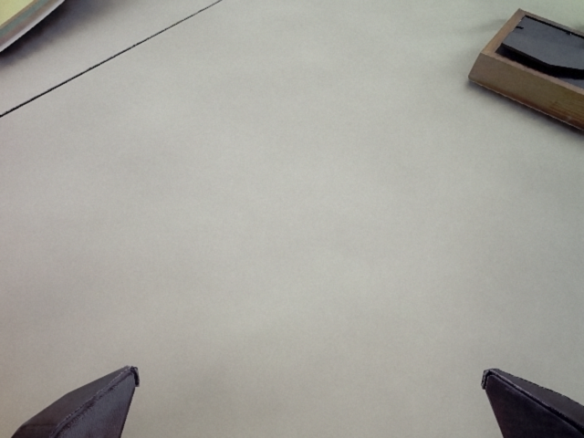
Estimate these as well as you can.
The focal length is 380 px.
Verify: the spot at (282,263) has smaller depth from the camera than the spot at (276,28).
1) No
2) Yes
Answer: 2)
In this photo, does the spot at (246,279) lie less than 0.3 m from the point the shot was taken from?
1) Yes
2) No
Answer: 1)
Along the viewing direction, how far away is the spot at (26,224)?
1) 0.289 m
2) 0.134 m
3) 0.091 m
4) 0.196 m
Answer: 4)
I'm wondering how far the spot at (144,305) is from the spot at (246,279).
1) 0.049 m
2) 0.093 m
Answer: 1)
